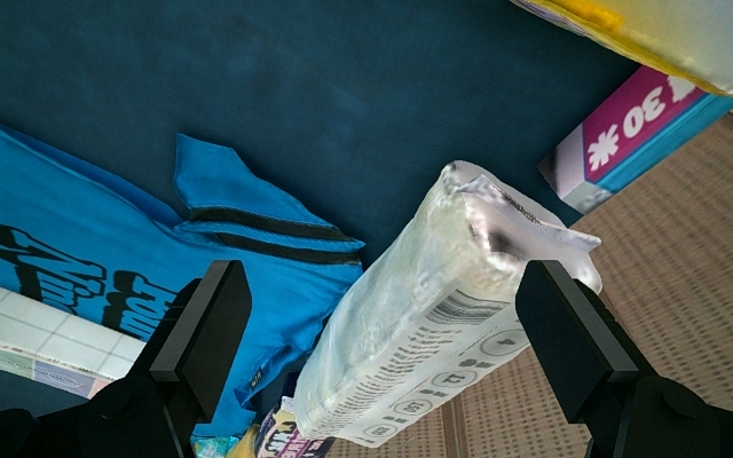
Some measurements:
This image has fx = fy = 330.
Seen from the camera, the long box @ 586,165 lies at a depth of eighteen centimetres.
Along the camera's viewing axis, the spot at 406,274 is twenty centimetres out.
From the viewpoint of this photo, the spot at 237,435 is fifty-eight centimetres away.
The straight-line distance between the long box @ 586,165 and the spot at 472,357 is fourteen centimetres.
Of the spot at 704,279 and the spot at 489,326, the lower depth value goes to the spot at 489,326.
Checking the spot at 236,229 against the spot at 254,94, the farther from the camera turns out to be the spot at 236,229.
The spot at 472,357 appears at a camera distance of twenty-three centimetres.
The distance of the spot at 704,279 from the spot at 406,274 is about ninety-one centimetres.
